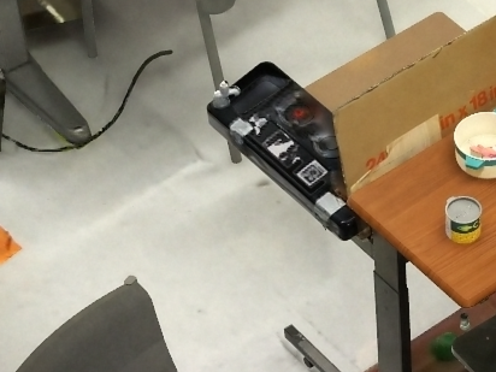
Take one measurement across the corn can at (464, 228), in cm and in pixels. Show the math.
Actual size ≈ 6.3 cm
Edge pixels: (445, 228), (480, 228)
Size in pixels = 480 - 445 = 35 px
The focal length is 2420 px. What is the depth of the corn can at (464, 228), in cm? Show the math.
Distance = focal length * actual size / size in pixels = 2420 * 6.3 / 35 = 435.6 cm
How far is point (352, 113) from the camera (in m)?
4.443
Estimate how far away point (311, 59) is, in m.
5.832
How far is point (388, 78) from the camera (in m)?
4.468
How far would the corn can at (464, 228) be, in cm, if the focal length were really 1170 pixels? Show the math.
Distance = focal length * actual size / size in pixels = 1170 * 6.3 / 35 = 210.6 cm
